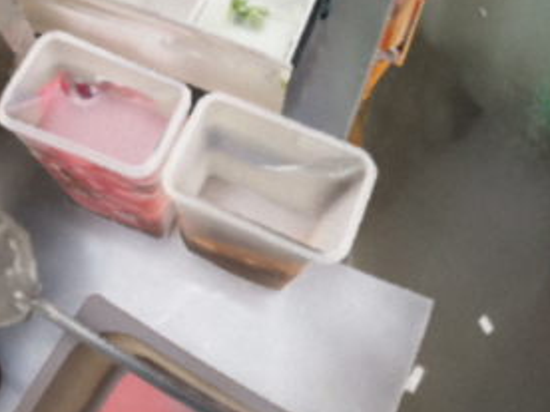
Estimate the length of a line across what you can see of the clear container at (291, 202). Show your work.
Actual span: about 14.2 cm
Edges: (167, 159), (356, 234)
Span in the image = sqrt((356 - 167)^2 + (234 - 159)^2) = 203 px
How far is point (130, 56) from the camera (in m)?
0.53
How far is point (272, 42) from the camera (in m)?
0.63
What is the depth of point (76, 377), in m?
0.48
